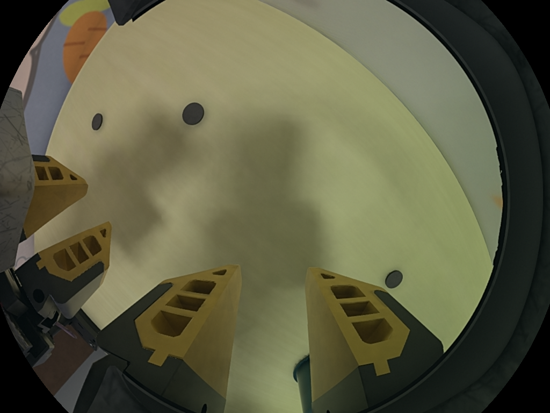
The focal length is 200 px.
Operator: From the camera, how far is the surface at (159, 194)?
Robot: Approx. 16 cm.
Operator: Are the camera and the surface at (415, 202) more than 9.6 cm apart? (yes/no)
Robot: Yes.
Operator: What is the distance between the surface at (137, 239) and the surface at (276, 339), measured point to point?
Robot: Approx. 18 cm.
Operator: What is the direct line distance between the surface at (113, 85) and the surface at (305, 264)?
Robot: Approx. 27 cm.
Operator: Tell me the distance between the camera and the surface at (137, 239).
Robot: Approx. 17 cm.
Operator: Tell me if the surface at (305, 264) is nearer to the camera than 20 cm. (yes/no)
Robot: Yes.
